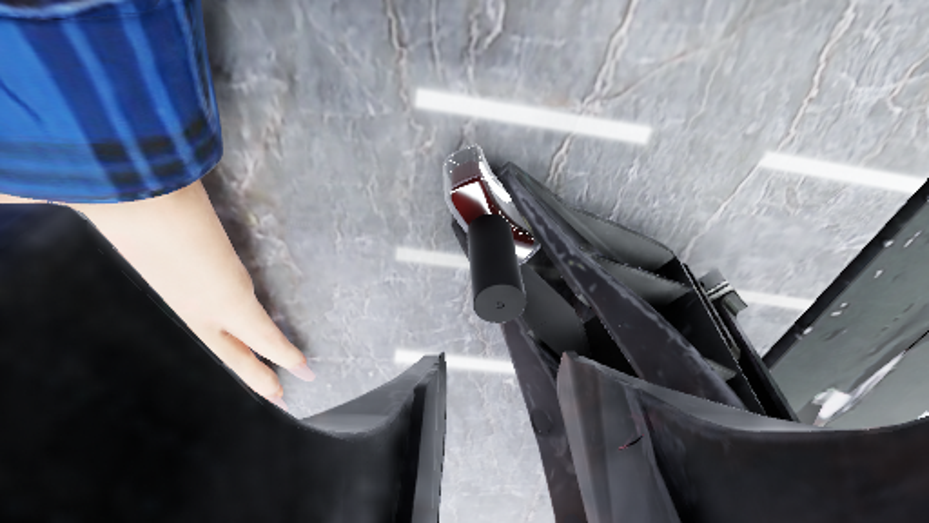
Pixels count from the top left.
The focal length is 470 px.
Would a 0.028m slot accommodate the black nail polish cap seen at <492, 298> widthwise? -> yes
